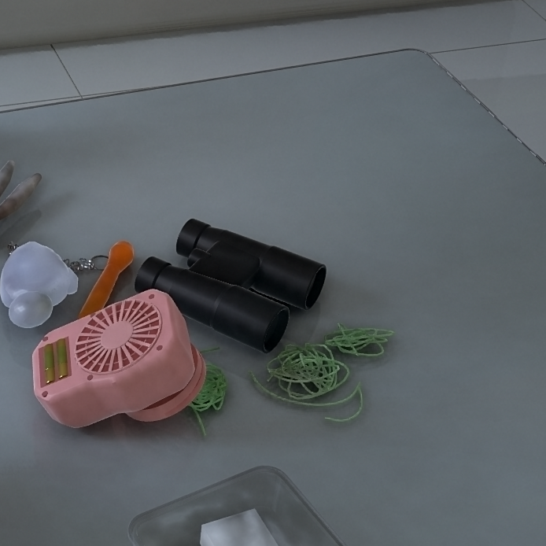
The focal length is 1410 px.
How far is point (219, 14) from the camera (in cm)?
232.5
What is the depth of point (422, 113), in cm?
137.9
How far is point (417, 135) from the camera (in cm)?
134.6
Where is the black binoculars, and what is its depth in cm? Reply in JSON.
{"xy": [204, 298], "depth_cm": 108.7}
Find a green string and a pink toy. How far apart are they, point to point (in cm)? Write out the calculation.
Green string: at (214, 393), depth ≈ 102.8 cm
Pink toy: at (149, 330), depth ≈ 97.6 cm
Gap in the image plane ≈ 6.9 cm
Depth gap = 102.8 - 97.6 = 5.2 cm
Total distance = √(gap in the image plane² + depth gap²) = √(6.9² + 5.2²) = 8.6 cm
